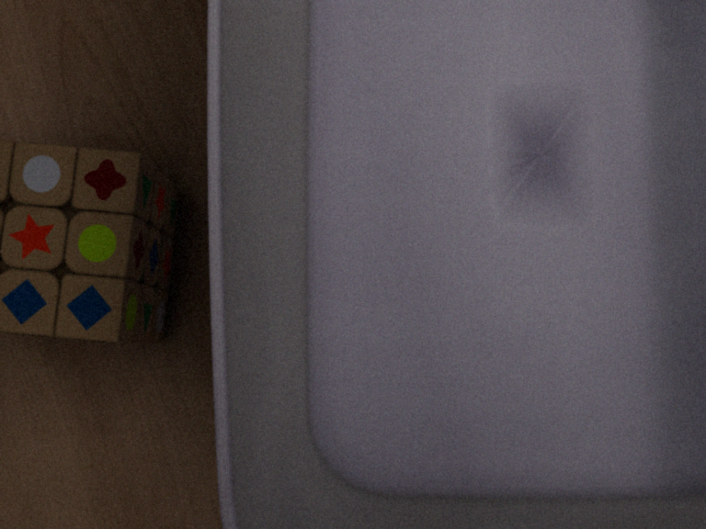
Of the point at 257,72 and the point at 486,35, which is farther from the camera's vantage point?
the point at 486,35

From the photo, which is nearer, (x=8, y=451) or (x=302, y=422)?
(x=302, y=422)

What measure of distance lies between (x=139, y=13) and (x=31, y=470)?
0.560 ft

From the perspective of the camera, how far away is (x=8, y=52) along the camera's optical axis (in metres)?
0.298

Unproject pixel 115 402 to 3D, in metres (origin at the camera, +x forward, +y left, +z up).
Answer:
(0.285, 0.084, -0.049)

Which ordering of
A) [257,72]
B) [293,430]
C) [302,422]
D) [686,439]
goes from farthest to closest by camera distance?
[686,439] → [302,422] → [293,430] → [257,72]

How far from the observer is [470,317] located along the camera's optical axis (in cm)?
28.2

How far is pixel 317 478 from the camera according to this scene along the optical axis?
9.58 inches

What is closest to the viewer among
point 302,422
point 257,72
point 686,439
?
point 257,72

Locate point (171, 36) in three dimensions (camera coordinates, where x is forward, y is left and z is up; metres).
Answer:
(0.299, 0.068, 0.085)

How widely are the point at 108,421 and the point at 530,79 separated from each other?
19.5cm

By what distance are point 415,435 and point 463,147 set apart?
103mm

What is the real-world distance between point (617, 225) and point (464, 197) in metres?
0.055

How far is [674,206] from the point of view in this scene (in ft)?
0.940

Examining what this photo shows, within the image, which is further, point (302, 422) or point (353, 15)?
point (353, 15)

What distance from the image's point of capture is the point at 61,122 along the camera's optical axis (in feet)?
0.970

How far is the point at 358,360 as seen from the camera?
28.0cm

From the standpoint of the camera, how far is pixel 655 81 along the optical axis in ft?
0.955

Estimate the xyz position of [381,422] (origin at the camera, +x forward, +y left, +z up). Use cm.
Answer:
(27.8, -1.0, -5.5)

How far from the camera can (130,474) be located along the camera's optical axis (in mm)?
283

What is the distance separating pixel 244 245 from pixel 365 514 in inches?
4.51

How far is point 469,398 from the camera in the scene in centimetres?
27.9

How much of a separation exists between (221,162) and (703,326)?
0.206 meters
